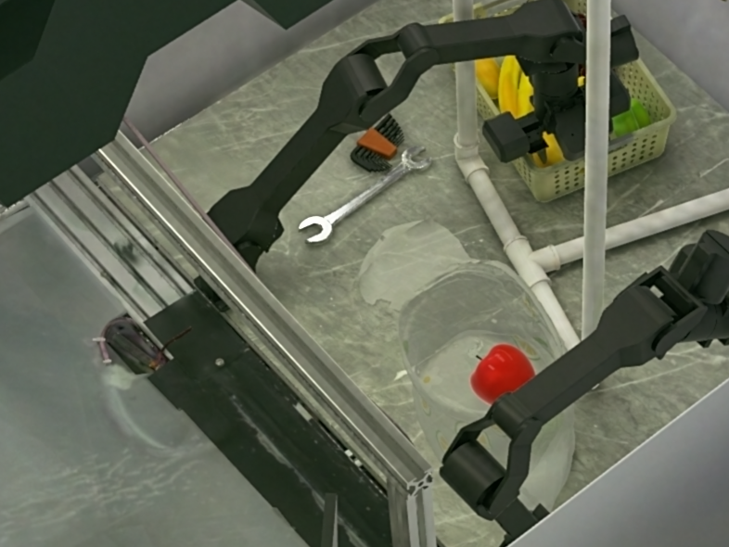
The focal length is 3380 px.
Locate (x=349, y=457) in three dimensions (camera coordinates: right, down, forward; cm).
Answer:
(-1.9, 22.6, 414.2)

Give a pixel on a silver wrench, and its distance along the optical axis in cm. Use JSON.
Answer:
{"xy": [378, 185], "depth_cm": 438.5}

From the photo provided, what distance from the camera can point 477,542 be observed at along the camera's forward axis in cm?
406.2

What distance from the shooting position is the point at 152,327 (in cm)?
427.1

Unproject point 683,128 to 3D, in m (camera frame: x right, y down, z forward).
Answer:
(0.417, -0.190, 4.429)

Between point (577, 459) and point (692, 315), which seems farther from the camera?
point (577, 459)

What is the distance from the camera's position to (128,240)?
14.297ft

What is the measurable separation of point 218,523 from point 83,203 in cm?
53.1

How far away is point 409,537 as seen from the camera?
3.09m

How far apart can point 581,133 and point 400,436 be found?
1246 mm

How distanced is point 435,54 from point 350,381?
1050 mm

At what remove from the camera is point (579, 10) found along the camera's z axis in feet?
14.83

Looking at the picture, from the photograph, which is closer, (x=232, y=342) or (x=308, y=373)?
(x=308, y=373)

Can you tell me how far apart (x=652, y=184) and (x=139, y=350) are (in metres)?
0.70

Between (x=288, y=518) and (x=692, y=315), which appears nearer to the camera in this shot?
(x=692, y=315)

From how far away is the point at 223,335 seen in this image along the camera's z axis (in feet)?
13.97

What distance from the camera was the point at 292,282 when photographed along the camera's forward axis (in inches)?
169.57

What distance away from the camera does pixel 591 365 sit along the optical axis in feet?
12.02
